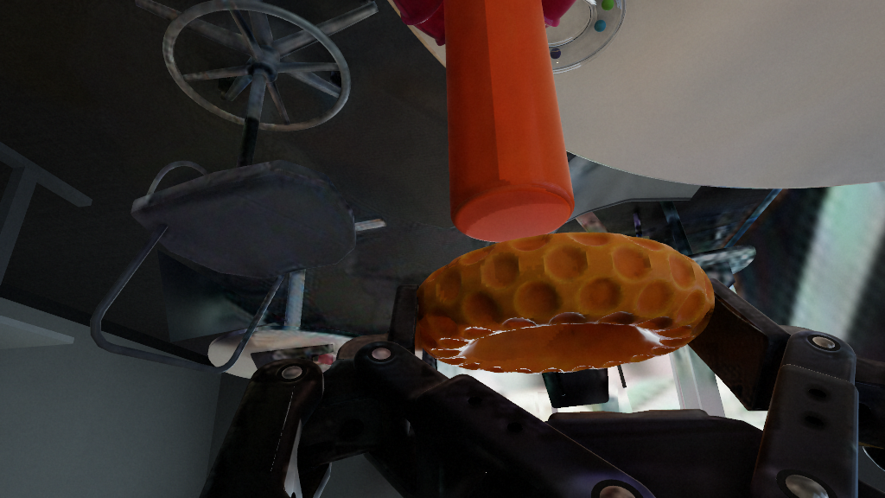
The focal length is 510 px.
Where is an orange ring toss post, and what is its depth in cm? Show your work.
Pixel: (506, 50)
Edge pixels: (447, 121), (560, 118)
Apparent size = sqrt((560 - 447)**2 + (121 - 118)**2) = 113 px
Physical size ~ 3.8 cm
Distance from the camera = focal length * physical size / apparent size = 510 * 3.8 / 113 = 17.2 cm
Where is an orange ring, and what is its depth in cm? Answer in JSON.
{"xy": [518, 301], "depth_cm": 11.9}
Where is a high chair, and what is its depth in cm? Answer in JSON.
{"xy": [270, 232], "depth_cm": 129.7}
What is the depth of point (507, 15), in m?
0.18
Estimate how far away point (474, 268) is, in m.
0.12
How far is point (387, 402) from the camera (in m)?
0.10
